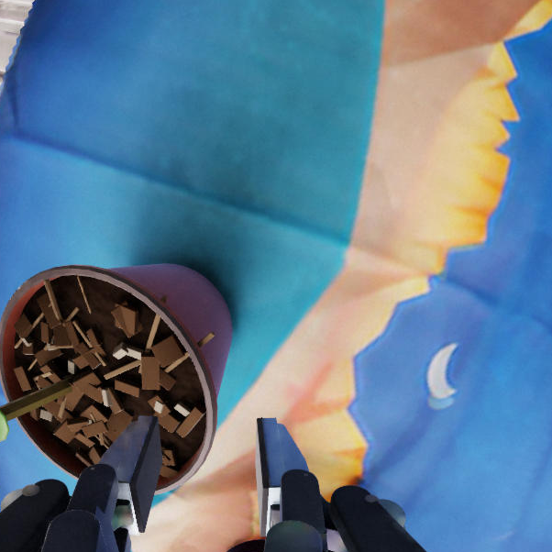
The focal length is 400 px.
<question>to reach the plant at <162, 366> the gripper should move how much each direction in its frame
(in cm) Reply in plain English.</question>
<answer>The gripper-frame move from the fingertips to the plant at <162, 366> is 1.9 cm left, 1.6 cm up and 2.1 cm forward.</answer>
<question>how far left or right do the fingers have to go to be in line with the point at <5, 128>
(in cm) Reply in plain English.</question>
<answer>The off-center distance of the point at <5, 128> from the gripper centerline is 16.6 cm left.</answer>
<question>What lateral and vertical jog brings the TCP onto the line toward the point at <418, 11> (cm)? Reply in plain English.</question>
<answer>In its own frame, the gripper should go toward the point at <418, 11> by 11.8 cm right and 19.9 cm up.</answer>
<question>The point at <5, 128> — how far ahead of the fingertips along the approach axis (cm)? Reply in plain English.</question>
<answer>For the fingertips to be even with the point at <5, 128>, the arm must advance 15.3 cm.</answer>
<question>From the fingertips, how far forward (along the gripper axis) is the point at <418, 11> (cm)? Reply in plain English.</question>
<answer>Moving straight along its axis, the tool tip reaches the level of the point at <418, 11> after 9.2 cm.</answer>
<question>In the wrist cam view, is the point at <5, 128> up or down from where the gripper points, and by how much (cm)? Reply in plain English.</question>
<answer>The up/down move of the end effector in its own frame that lines it up with the point at <5, 128> is 14.1 cm up.</answer>
